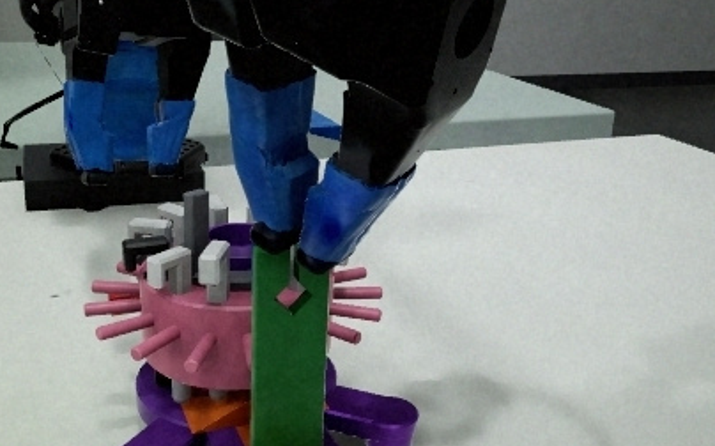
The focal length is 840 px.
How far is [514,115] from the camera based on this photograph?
37.83 inches

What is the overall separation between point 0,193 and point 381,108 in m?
0.506

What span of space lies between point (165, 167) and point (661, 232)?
369 mm

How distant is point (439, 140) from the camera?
925 mm

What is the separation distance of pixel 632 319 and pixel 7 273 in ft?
1.167

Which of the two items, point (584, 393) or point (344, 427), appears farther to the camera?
point (584, 393)

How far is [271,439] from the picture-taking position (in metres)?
0.280

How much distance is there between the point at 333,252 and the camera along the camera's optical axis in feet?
0.723

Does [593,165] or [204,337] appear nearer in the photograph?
[204,337]

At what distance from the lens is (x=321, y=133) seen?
0.861 metres

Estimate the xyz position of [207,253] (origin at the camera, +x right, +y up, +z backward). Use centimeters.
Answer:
(-5.0, -1.0, -28.2)

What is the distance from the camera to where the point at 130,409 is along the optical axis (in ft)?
1.189

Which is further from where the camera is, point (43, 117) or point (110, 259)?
point (43, 117)

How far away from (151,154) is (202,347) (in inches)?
6.69

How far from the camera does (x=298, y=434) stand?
11.14 inches

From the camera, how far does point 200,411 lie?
311 mm

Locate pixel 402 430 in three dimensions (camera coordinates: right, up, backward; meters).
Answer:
(0.017, -0.078, -0.315)
